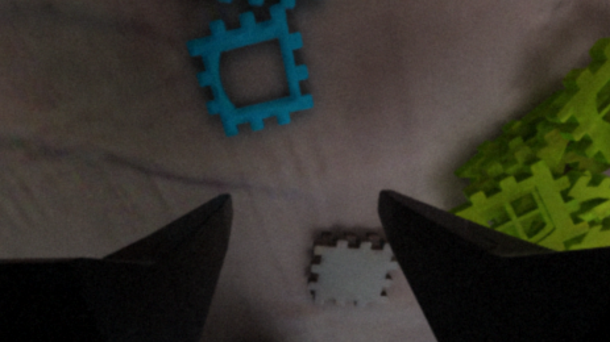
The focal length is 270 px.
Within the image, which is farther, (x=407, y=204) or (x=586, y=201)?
(x=586, y=201)

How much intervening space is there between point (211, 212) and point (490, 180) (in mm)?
138

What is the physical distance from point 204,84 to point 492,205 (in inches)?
6.14

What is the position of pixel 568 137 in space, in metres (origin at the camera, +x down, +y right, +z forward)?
(-0.015, 0.118, 0.135)

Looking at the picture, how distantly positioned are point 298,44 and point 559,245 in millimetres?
167

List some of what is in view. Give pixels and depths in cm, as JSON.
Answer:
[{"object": "lime window tile", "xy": [606, 63], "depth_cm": 12.3}, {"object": "blue frame tile", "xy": [266, 30], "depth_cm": 12.4}]

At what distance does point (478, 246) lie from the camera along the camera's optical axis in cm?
6.5

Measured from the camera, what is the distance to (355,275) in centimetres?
17.5

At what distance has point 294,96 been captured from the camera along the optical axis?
13.6 cm

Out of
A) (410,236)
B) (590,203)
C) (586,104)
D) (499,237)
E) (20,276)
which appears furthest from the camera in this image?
(590,203)

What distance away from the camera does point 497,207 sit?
14.6 cm

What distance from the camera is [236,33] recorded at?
0.402ft

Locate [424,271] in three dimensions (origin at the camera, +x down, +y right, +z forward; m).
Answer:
(0.030, 0.035, 0.084)

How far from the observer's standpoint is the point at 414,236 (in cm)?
8.8

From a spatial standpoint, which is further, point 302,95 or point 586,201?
point 586,201

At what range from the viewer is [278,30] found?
0.124 m

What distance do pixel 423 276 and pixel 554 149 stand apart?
10.8 cm

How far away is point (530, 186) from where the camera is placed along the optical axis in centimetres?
14.1
